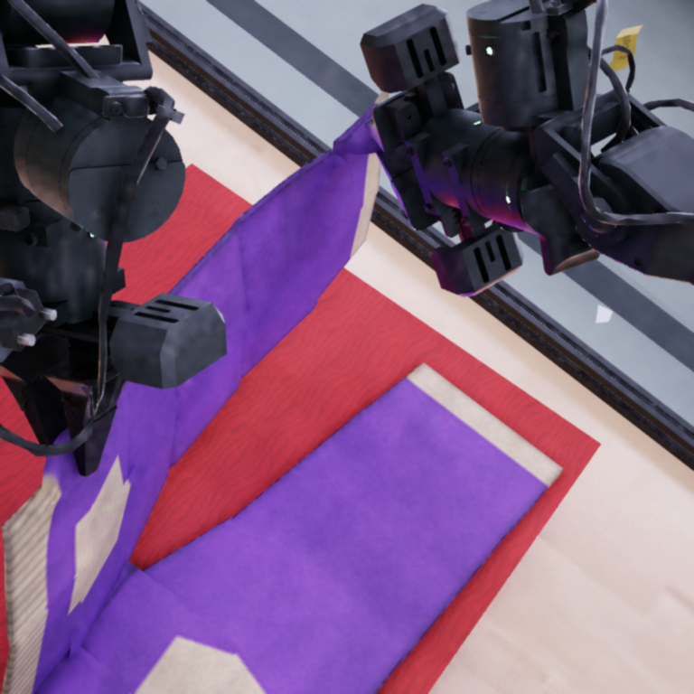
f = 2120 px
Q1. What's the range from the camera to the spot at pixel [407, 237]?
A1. 1.68 m

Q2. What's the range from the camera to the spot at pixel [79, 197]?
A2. 0.92 m

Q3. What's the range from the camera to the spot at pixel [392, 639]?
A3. 1.31 m

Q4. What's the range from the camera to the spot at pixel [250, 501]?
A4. 1.35 m

